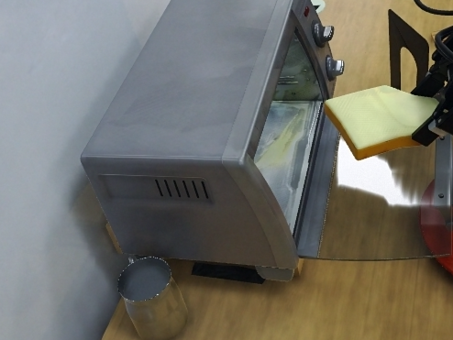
how wide the small metal container near (148,307) is?
(1) 6.9 cm (2) 12.7 cm (3) 3.7 cm
1
What's the straight distance from the bread slice toy near (381,123) over to the small metal container near (148,307)?
(1) 62.6 cm (2) 35.1 cm
2
Tell me how far into the scene the bread slice toy near (381,123) sits, measured from the camera.
(1) 300.1 cm (2) 75.8 cm (3) 189.8 cm (4) 120.0 cm
2
how long the small metal container near (148,307) is?
(1) 37.6 cm (2) 10.6 cm (3) 70.8 cm (4) 20.0 cm
2
